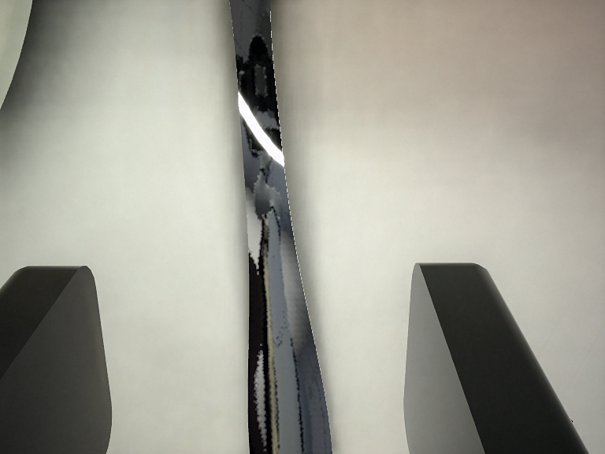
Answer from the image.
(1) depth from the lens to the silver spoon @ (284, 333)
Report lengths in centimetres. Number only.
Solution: 14
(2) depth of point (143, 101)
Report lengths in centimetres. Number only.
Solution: 12
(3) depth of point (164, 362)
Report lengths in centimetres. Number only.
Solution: 14
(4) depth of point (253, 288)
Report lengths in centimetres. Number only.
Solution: 13
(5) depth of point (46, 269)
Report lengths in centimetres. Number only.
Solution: 6
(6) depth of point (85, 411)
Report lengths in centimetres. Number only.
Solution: 7
